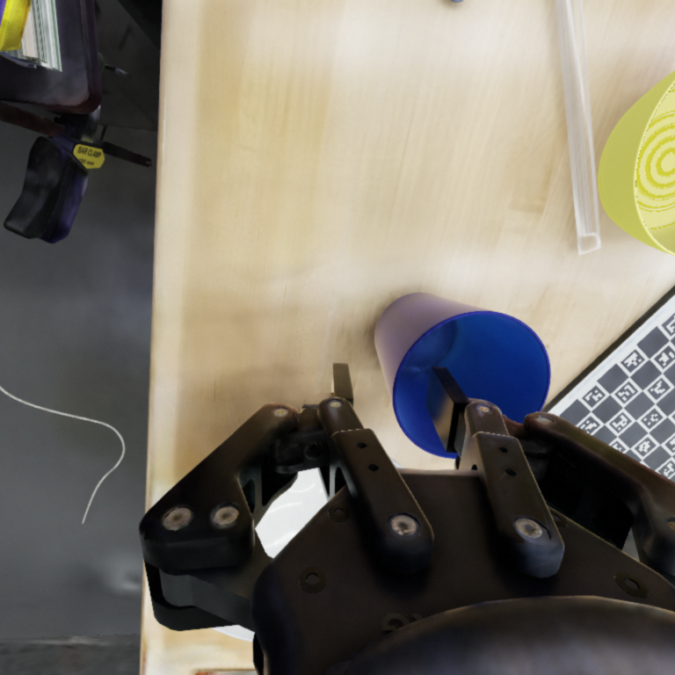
which way in the cam pic up or down so the jaws face the point at <618, 390> -> down
If the end effector wanted to touch the clear plastic tube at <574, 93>, how should it shift along each of its own axes in mm? -> right: 125 millimeters, then up: 147 millimeters, then forward: 106 millimeters
Of the point at <644, 432> and the point at <211, 74>, which do my fingertips lie closer to? -> the point at <211, 74>
Relative to where the hand is now, is the point at <618, 390> left or right? -> right
how far away is the point at <618, 390> from the camera in this shot
Measure in mm. -> 303 millimeters
